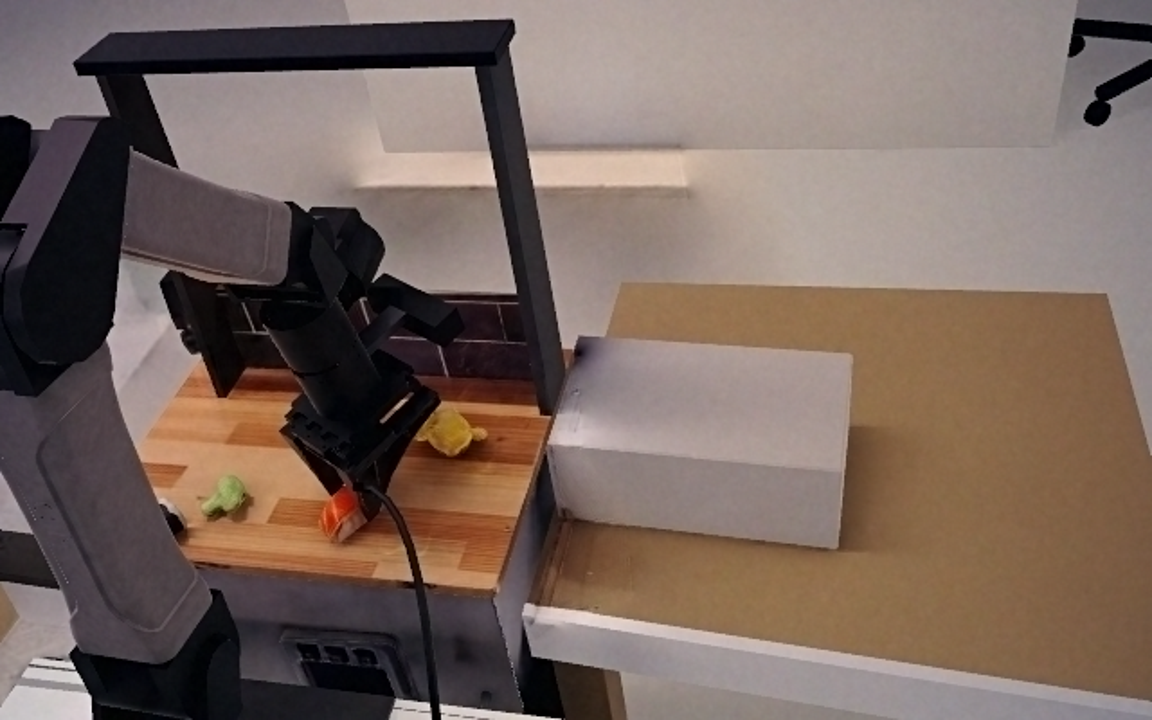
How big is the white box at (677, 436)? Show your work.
True size ≈ 26.5 cm
Edge pixels: (552, 425), (845, 451)
Size in the image = √((845 - 552)² + (451 - 425)²) = 294 px
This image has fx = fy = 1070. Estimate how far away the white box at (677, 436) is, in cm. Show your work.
Depth = focal length × true size / size in the image = 1070 × 26.5 / 294 = 96.4 cm
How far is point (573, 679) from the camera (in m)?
1.04
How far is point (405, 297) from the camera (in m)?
0.88
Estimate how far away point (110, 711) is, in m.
0.67
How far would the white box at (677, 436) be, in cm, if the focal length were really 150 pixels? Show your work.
Depth = focal length × true size / size in the image = 150 × 26.5 / 294 = 13.5 cm
